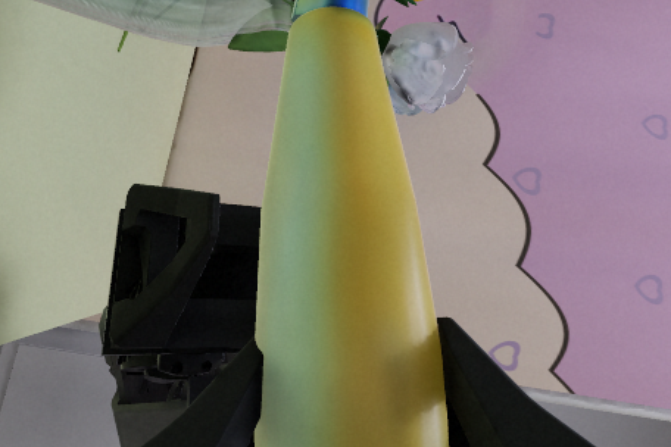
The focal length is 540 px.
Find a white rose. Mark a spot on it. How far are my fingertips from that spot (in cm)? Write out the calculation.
Where the fingertips would meet: at (355, 349), depth ≈ 10.9 cm
White rose: at (436, 78), depth ≈ 23.0 cm
Ahead = object depth − fingertip depth = 23.0 − 10.9 = 12.1 cm
Right of the fingertips ≈ 3.5 cm
Down from the fingertips ≈ -7.0 cm
Total distance = √(ahead² + right² + down²) = √(12.1² + 3.5² + (-7.0)²) = 14.4 cm
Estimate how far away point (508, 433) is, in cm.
6.4
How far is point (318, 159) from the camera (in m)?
0.10
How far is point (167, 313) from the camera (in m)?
0.20
